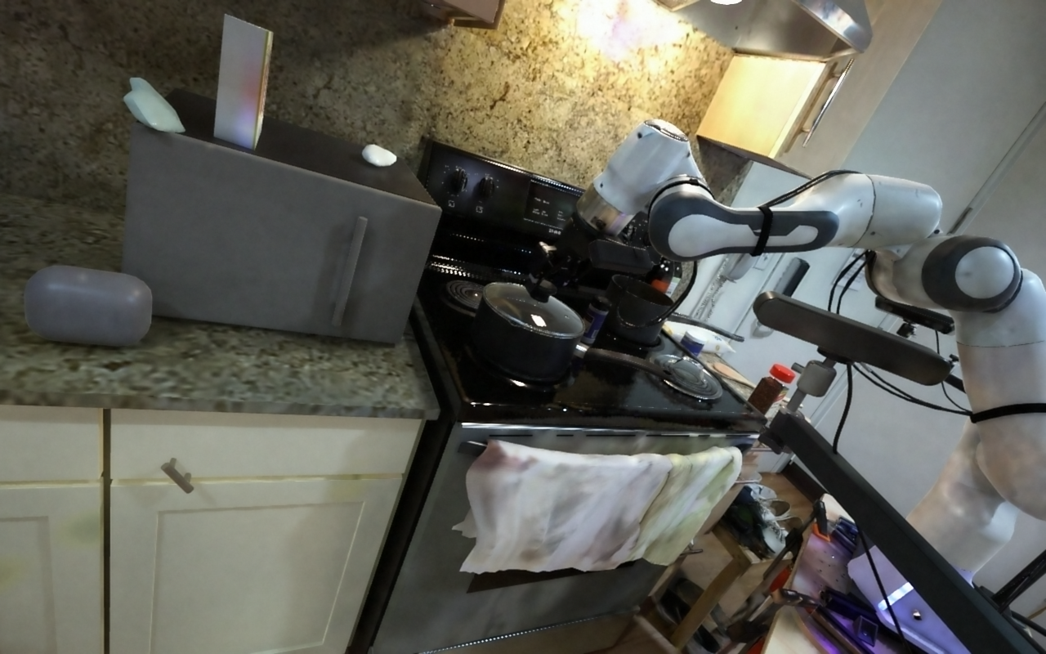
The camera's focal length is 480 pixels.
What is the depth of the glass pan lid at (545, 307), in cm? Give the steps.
Actual span ≈ 20.5 cm
Edges: (483, 287), (582, 319)
Span in pixels = √((582 - 483)² + (319 - 287)²) = 104 px
Depth = focal length × actual span / span in pixels = 480 × 20.5 / 104 = 94.6 cm
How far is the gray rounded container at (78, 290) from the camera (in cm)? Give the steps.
Actual span ≈ 10.0 cm
Edges: (84, 343), (90, 269)
Span in pixels = √((90 - 84)² + (343 - 269)²) = 74 px
Depth = focal length × actual span / span in pixels = 480 × 10.0 / 74 = 64.9 cm
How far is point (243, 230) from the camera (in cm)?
74.2
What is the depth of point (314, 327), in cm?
85.9
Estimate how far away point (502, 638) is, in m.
1.166
